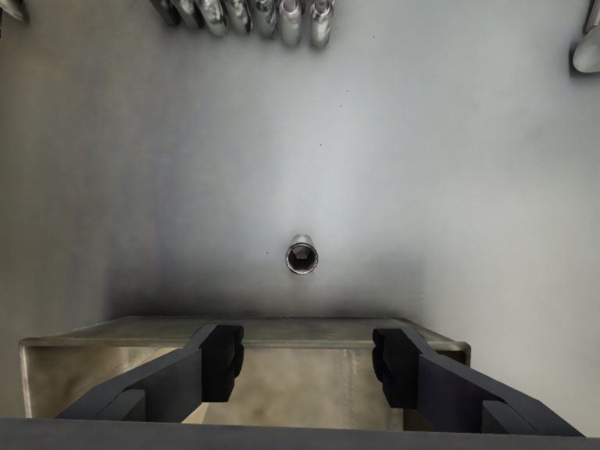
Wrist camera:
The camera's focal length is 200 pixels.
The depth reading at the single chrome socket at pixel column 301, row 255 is 5.1 inches.
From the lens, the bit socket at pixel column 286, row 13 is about 4.9 inches away.
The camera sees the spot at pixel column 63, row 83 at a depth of 6.0 inches.
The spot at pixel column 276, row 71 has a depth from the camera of 5.8 inches.
